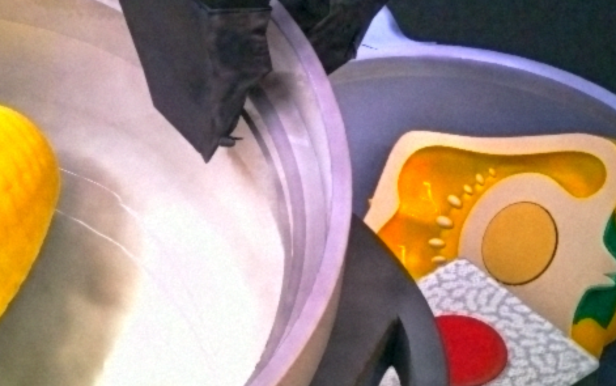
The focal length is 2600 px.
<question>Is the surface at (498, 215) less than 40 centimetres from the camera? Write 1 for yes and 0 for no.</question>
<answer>0</answer>
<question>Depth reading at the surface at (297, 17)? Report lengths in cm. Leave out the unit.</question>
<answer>36.7</answer>
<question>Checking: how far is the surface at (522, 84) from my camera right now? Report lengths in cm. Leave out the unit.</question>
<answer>50.6</answer>
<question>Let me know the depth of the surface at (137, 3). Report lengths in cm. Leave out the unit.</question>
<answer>36.2</answer>
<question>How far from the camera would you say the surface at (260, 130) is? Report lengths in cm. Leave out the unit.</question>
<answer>37.0</answer>
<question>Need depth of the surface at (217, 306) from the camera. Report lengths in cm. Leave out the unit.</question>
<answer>40.2</answer>
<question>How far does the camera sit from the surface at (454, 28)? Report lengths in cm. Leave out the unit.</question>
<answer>58.6</answer>
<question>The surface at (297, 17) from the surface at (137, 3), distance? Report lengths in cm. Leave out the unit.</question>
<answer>2.3</answer>
